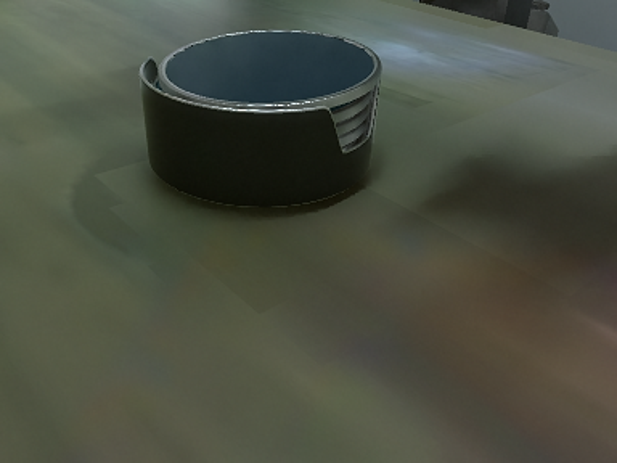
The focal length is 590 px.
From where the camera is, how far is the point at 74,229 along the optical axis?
0.24 m

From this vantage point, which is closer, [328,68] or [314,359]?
[314,359]

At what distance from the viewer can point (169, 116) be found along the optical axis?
251 millimetres

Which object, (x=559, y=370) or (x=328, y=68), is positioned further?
(x=328, y=68)

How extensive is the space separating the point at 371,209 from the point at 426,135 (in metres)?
0.09

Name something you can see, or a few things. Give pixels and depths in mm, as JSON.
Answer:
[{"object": "black coaster holder", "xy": [256, 140], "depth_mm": 243}, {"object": "dark blue coaster", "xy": [209, 63], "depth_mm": 285}]

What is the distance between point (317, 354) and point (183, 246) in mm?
78

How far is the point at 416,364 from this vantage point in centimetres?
18.7

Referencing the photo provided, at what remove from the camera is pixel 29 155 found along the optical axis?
0.30 m

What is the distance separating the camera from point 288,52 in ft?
0.98

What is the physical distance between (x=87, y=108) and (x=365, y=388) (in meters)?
0.26

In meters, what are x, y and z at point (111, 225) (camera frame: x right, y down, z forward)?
(-0.081, -0.002, 0.246)

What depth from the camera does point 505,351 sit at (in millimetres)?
193

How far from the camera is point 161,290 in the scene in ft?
0.70

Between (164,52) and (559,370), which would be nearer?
(559,370)

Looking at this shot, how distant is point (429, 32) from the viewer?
537 mm

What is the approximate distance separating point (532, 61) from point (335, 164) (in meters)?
0.29

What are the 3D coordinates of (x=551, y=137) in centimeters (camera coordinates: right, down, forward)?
(14.2, -5.5, 34.5)
